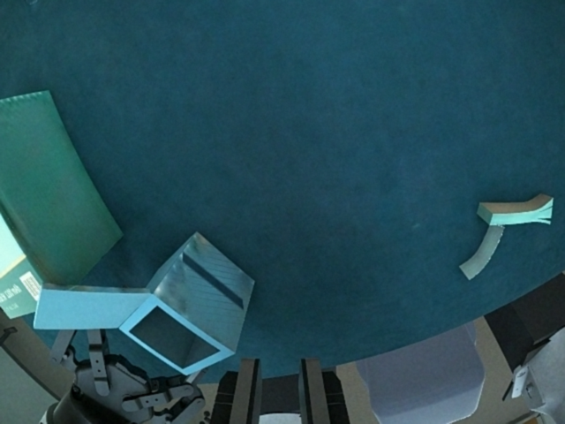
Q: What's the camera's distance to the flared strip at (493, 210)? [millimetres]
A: 177 mm
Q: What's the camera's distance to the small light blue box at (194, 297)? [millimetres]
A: 182 mm
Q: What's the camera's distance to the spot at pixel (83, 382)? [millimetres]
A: 168 mm
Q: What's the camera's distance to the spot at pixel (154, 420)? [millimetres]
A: 195 mm
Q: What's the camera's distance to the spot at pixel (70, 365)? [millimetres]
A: 170 mm
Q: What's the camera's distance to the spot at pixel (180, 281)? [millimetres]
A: 181 mm
